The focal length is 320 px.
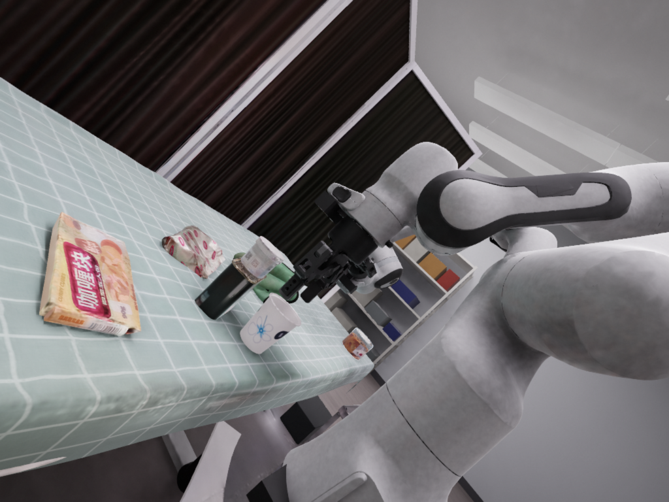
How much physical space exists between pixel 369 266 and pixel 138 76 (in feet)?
2.47

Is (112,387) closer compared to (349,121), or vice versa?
(112,387)

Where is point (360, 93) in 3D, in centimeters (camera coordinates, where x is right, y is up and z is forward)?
(11.0, 66.8, 137.6)

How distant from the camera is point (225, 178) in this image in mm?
1178

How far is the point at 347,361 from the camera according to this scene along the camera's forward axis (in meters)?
0.92

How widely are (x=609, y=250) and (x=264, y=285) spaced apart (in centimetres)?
63.7

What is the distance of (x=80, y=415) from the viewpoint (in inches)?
9.94

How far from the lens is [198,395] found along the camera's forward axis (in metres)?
0.37

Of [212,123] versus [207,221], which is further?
[212,123]

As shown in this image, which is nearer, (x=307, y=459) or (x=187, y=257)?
(x=307, y=459)

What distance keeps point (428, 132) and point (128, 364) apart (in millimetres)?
1552

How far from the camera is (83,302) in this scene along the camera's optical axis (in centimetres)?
29.8

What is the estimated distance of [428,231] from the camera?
41.3 cm

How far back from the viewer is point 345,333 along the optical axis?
3.948 feet

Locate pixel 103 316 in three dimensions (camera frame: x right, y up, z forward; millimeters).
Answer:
(-217, -61, 305)

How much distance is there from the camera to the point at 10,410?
0.687 feet

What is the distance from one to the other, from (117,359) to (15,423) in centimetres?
8.6
